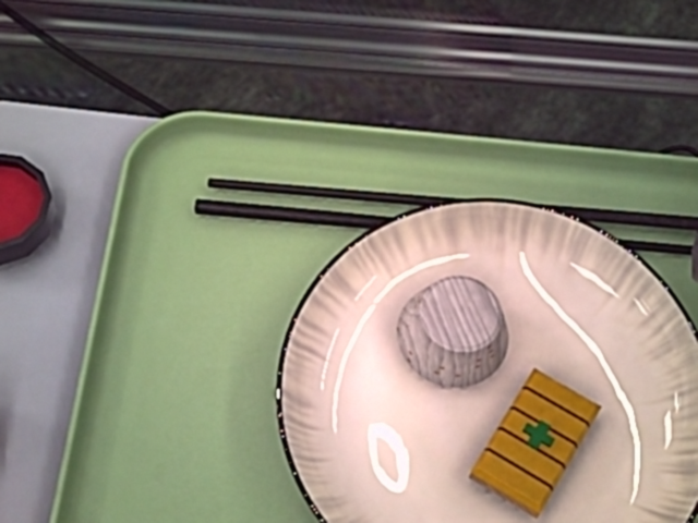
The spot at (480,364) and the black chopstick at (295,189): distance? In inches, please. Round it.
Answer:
5
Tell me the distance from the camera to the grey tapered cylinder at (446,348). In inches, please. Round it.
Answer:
19
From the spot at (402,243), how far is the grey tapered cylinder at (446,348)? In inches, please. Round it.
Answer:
2
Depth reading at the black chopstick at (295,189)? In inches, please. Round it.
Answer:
22
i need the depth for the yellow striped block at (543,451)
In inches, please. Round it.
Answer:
19
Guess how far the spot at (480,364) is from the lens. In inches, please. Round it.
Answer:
20
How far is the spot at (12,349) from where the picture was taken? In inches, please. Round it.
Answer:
21
